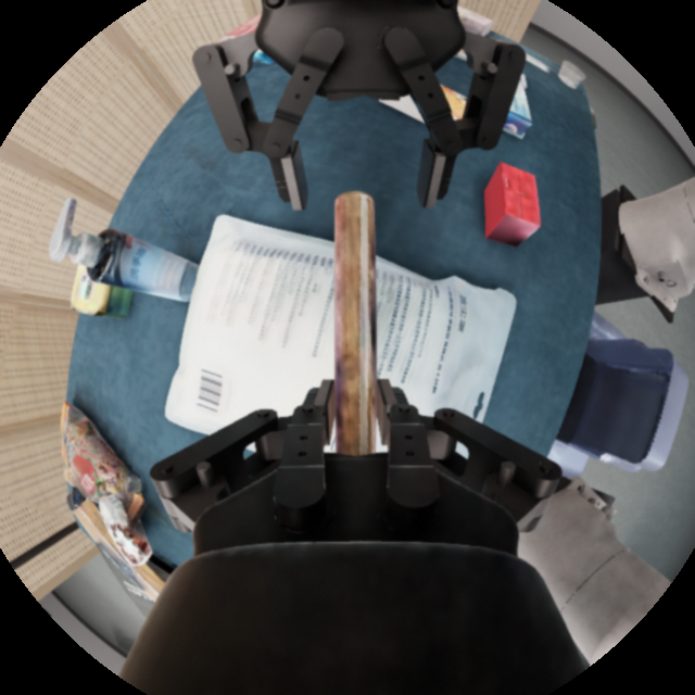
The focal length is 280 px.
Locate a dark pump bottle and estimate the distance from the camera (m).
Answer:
[174, 276], 0.224 m

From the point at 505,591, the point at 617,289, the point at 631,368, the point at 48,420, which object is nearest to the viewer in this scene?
the point at 505,591

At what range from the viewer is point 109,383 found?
11.33 inches

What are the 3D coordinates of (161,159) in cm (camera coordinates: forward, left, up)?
(28.3, 28.4, 28.7)

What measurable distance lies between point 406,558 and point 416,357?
0.698 ft

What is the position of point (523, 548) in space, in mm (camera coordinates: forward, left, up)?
(228, -219, -250)

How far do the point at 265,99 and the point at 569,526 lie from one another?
69.2 cm

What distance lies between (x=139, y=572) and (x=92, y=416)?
0.876 ft

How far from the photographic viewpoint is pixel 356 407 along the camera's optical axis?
0.14 metres

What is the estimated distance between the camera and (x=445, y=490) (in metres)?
0.07

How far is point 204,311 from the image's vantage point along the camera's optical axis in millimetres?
232

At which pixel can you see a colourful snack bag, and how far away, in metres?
(93, 453), 0.250 metres

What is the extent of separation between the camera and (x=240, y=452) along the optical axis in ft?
0.30

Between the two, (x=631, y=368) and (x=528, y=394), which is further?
(x=631, y=368)

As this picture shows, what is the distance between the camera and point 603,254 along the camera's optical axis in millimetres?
293

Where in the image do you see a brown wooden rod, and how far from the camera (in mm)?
(358, 226), 142 mm

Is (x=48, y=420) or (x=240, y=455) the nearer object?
(x=240, y=455)

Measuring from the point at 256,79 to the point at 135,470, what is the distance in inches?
24.75

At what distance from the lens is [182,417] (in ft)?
0.85

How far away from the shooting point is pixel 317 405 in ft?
0.39
